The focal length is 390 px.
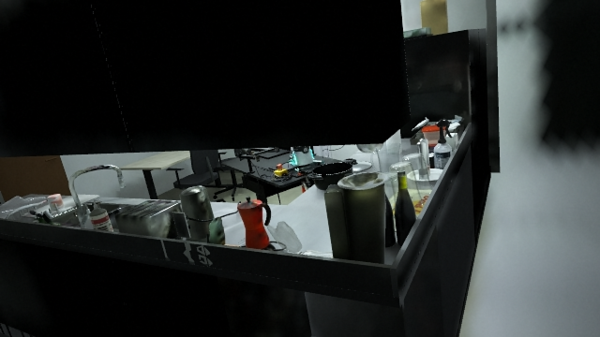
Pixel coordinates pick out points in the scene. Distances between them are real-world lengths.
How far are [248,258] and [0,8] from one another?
1.57 metres

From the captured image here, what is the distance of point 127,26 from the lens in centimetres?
139.0

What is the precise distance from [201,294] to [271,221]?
0.49 m

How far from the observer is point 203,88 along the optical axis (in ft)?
4.30

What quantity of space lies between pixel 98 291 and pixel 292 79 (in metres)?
1.70

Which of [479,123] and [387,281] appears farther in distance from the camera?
[479,123]

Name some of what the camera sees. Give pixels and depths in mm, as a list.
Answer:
- spray bottle [442, 159]: 2238 mm
- red coffee pot [252, 228]: 1570 mm
- wine bottle [406, 223]: 1456 mm

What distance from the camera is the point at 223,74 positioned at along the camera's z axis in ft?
4.11

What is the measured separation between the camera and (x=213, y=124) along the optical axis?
52.80 inches

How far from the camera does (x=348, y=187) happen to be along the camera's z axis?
121.9 centimetres

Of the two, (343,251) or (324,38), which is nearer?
(324,38)

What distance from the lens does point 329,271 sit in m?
1.29

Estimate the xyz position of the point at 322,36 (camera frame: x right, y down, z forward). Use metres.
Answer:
(0.060, -0.360, 1.058)

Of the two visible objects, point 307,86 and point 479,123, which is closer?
point 307,86

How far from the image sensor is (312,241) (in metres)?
1.67

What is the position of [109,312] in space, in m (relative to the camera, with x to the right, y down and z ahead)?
(-1.037, 0.782, 2.105)

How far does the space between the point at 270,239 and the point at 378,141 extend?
2.819ft

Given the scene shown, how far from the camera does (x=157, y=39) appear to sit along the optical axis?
4.402 ft
